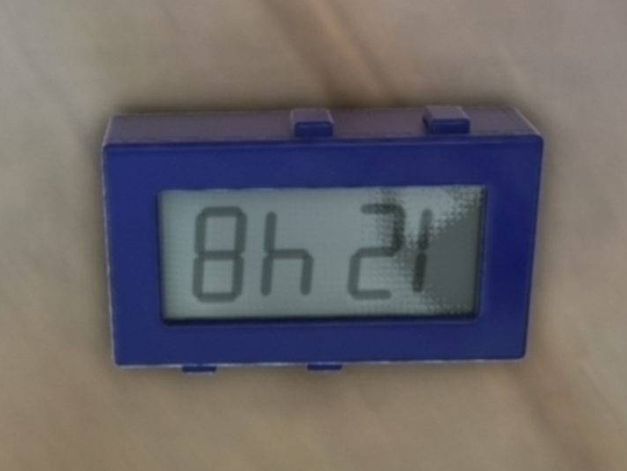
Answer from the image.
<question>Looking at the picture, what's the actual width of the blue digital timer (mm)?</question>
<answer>about 37 millimeters</answer>
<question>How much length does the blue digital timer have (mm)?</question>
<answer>about 58 millimeters</answer>
